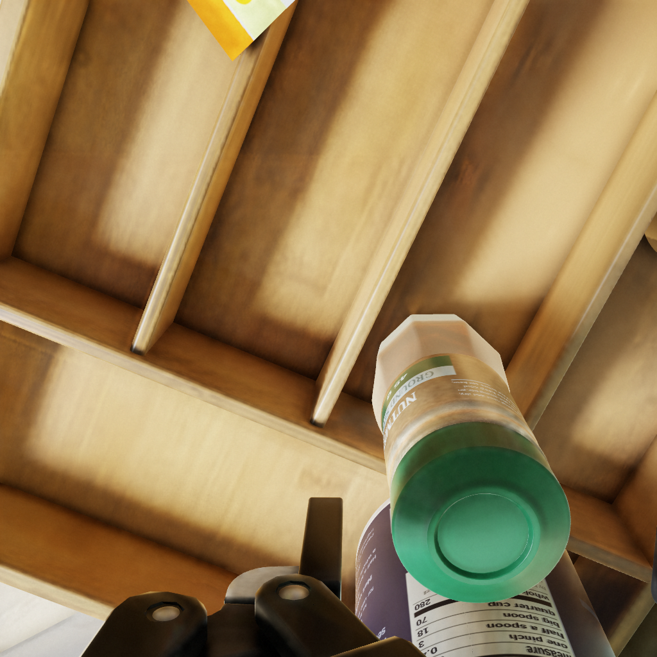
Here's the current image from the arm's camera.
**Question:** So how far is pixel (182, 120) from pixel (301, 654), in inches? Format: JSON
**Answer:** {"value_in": 8.0}

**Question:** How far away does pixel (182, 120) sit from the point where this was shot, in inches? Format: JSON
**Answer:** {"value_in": 10.1}

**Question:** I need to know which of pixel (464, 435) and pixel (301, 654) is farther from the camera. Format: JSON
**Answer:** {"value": "pixel (464, 435)"}

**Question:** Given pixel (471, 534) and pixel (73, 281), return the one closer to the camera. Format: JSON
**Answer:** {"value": "pixel (471, 534)"}

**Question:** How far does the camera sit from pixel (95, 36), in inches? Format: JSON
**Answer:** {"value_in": 9.9}

